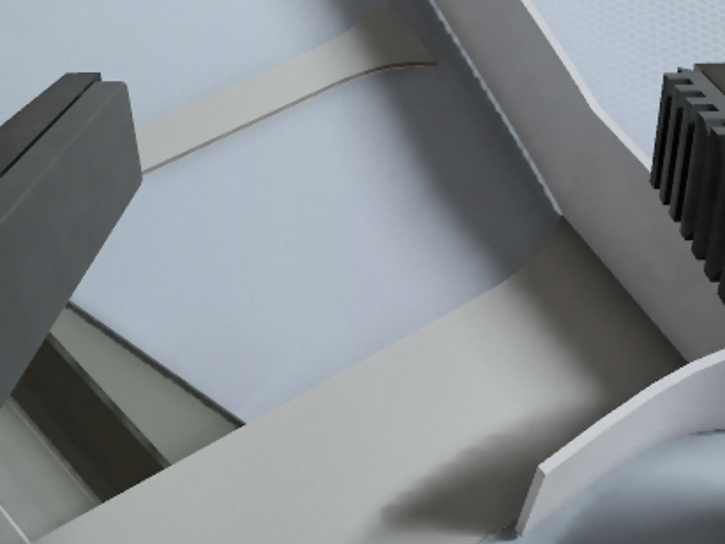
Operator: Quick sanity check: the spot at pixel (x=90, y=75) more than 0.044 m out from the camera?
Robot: Yes.
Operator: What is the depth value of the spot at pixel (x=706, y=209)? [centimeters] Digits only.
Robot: 7.9
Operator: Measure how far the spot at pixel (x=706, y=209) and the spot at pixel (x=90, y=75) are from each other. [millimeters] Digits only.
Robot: 63
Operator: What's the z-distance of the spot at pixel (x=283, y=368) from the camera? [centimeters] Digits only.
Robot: 26.1
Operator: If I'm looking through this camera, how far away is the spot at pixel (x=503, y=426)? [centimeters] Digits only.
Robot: 24.6
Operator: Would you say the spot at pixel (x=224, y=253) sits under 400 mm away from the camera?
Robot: Yes.
